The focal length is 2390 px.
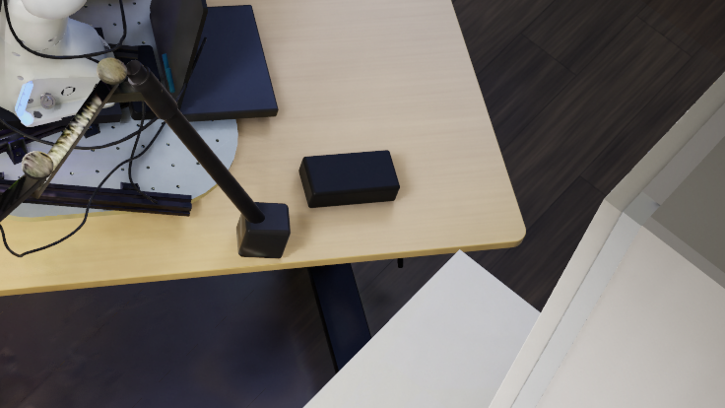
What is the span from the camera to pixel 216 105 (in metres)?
3.771

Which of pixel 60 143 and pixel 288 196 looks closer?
pixel 60 143

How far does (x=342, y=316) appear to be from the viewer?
14.797ft

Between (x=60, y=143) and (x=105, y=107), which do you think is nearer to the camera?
(x=60, y=143)

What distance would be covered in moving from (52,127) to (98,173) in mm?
101

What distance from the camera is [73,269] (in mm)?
3584

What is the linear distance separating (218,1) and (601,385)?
1.927 m

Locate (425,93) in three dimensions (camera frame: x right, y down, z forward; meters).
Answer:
(0.103, -0.182, 3.921)

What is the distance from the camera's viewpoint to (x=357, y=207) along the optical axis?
3.763 m

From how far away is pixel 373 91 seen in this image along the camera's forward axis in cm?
390.0

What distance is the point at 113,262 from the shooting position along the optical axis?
360.7 centimetres

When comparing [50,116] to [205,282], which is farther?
[205,282]

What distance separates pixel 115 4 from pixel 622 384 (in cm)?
193.0

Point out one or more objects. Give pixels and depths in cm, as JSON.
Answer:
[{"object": "black rectangular block", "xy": [336, 181], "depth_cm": 372.9}]

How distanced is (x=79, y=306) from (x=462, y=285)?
113.3cm

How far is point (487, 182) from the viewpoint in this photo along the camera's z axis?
3846mm

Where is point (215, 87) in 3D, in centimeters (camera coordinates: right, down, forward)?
(-23.4, -18.5, 379.1)

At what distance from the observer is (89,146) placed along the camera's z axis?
12.140 feet
